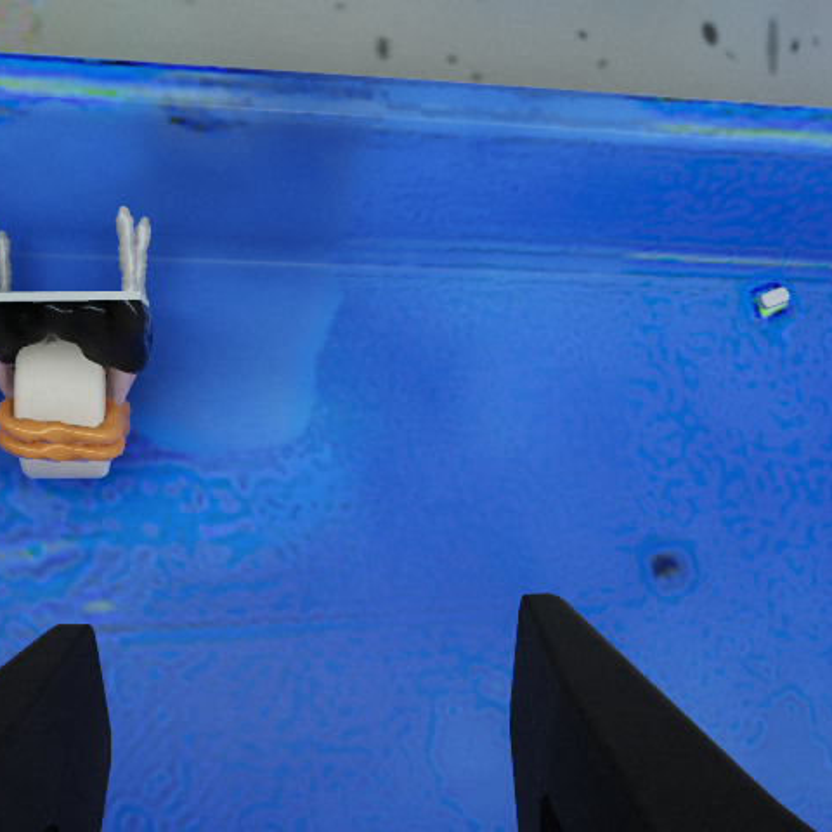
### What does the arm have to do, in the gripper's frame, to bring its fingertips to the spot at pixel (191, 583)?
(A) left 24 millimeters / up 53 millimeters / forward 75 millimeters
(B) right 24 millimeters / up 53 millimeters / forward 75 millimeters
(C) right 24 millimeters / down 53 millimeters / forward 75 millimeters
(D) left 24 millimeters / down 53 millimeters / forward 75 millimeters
D

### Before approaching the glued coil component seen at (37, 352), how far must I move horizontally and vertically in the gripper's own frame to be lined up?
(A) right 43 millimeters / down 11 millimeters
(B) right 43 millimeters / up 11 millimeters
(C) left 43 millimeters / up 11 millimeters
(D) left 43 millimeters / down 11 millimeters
D

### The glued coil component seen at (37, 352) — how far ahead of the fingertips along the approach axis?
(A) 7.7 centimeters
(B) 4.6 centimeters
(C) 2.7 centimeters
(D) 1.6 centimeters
A

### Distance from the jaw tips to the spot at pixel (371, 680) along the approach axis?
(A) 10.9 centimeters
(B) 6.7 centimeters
B

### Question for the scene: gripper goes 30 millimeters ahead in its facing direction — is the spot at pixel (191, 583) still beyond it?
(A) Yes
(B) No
A

